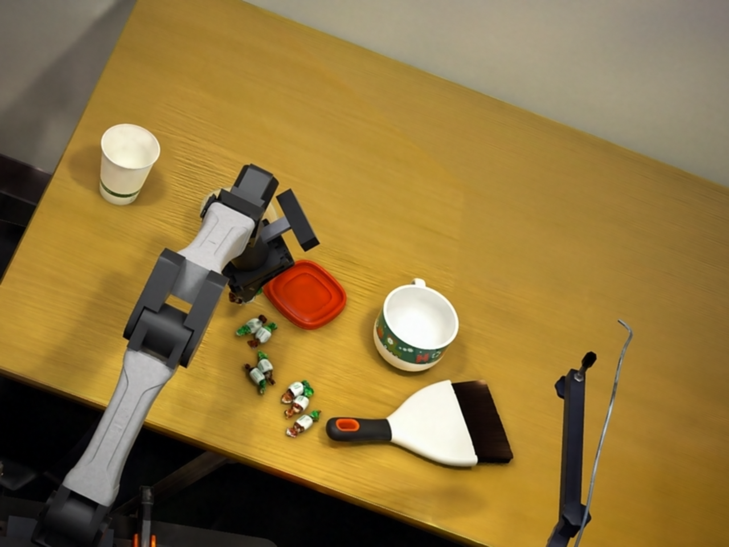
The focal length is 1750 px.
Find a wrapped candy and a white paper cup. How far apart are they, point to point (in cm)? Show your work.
Wrapped candy: pixel (299, 401), depth ≈ 260.2 cm
White paper cup: pixel (123, 147), depth ≈ 273.7 cm
Gap in the image plane ≈ 47.9 cm
Depth gap = 273.7 - 260.2 = 13.5 cm
Total distance = √(gap in the image plane² + depth gap²) = √(47.9² + 13.5²) = 49.8 cm
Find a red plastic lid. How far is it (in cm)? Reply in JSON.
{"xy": [311, 310], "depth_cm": 272.3}
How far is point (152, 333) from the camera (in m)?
2.174
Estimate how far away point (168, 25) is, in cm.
301.1
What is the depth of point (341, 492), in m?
2.548
